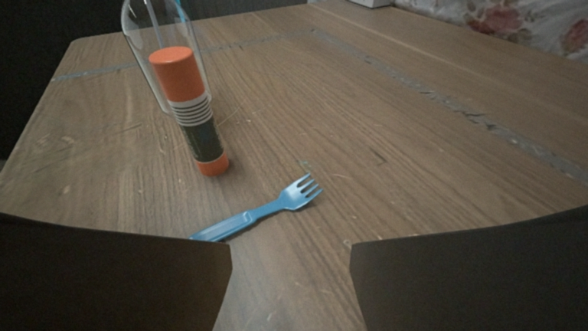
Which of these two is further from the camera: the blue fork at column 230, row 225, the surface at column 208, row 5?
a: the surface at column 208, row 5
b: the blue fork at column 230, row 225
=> a
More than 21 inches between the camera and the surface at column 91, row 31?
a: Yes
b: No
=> a
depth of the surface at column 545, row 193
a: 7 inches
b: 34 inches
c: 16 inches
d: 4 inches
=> a
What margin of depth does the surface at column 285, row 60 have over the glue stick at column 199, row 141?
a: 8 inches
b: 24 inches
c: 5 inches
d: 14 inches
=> a
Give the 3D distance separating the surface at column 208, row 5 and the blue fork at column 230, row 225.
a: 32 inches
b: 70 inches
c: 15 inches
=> b
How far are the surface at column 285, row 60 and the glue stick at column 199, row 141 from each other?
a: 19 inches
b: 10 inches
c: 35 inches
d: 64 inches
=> b
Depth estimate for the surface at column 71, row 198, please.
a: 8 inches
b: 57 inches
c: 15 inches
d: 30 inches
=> a
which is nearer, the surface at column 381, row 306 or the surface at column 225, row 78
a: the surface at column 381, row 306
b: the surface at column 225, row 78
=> a
